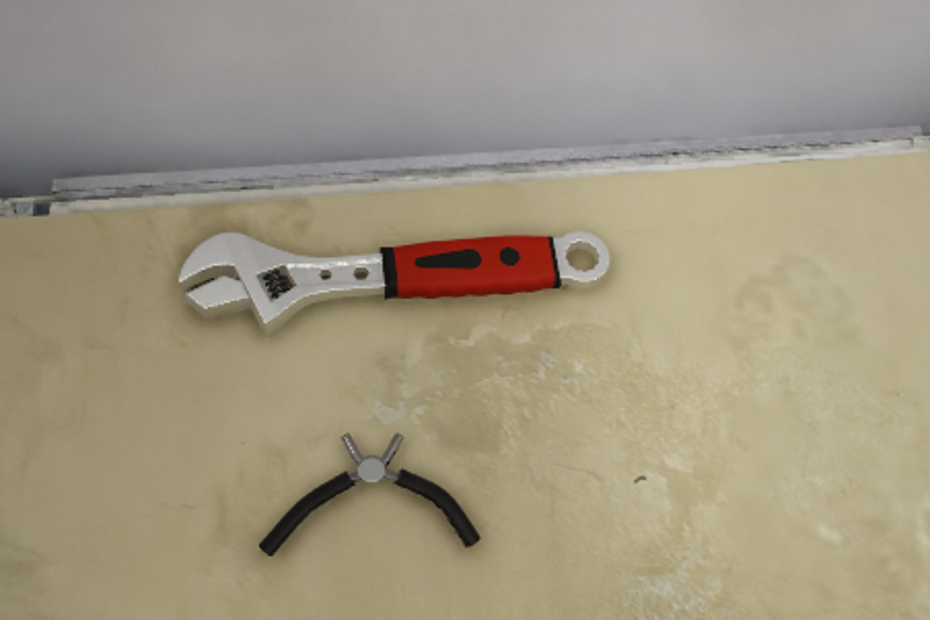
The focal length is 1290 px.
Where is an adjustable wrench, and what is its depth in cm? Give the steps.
Pixel: (519, 268)
Opposite edges: (179, 285), (598, 283)
Size in pixels = sqrt((598 - 179)^2 + (285 - 283)^2) = 419 px
Actual size: about 25.0 cm
Depth = focal length * actual size / size in pixels = 1290 * 25.0 / 419 = 77.0 cm
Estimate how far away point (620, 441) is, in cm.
73.6
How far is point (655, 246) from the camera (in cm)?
80.2
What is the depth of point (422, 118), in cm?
83.2
